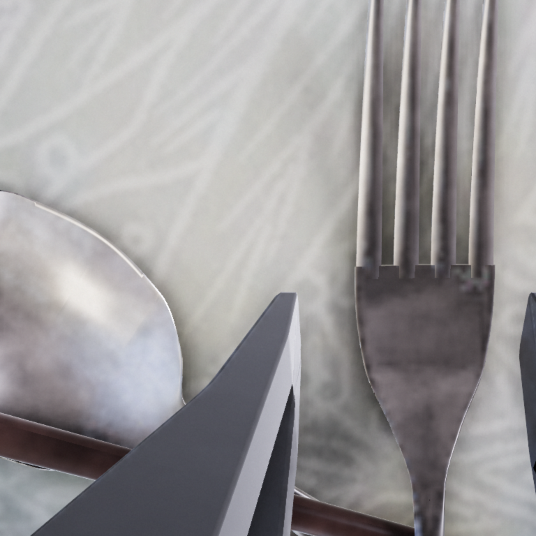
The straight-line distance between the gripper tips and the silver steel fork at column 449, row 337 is 1.3 cm.
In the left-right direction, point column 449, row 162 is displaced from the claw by 0.7 cm to the right.
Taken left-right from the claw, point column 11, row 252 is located 6.8 cm to the left.
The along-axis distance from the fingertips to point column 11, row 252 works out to 1.3 cm.
